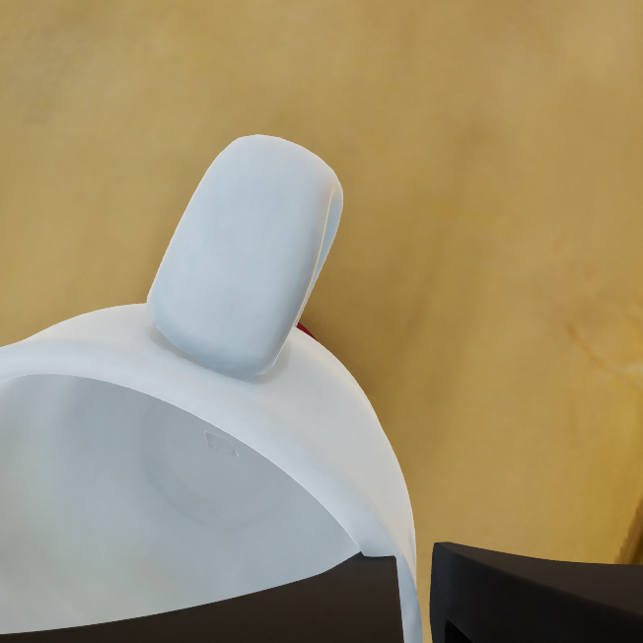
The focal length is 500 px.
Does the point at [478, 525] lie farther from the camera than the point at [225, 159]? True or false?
True.
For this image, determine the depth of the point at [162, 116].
15.7 cm.
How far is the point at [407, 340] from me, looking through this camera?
16.7 cm.
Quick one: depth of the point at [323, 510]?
14.1 cm.
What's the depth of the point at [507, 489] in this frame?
17.3 cm.
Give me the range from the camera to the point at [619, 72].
17.7 cm.
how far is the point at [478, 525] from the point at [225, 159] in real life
16.2 cm.
